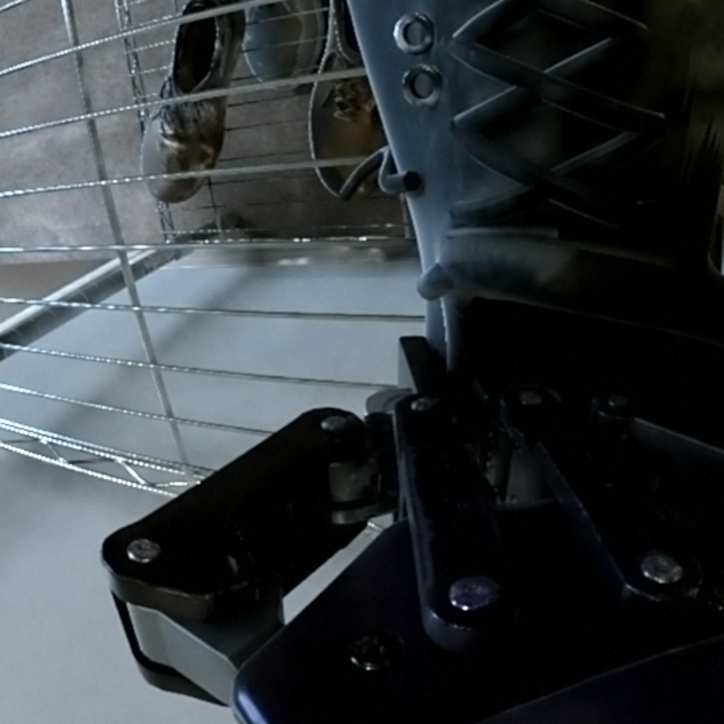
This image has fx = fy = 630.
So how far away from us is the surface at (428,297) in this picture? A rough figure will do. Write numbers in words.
five inches

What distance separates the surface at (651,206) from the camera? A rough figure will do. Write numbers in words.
three inches

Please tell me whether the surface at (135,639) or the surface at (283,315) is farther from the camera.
the surface at (283,315)

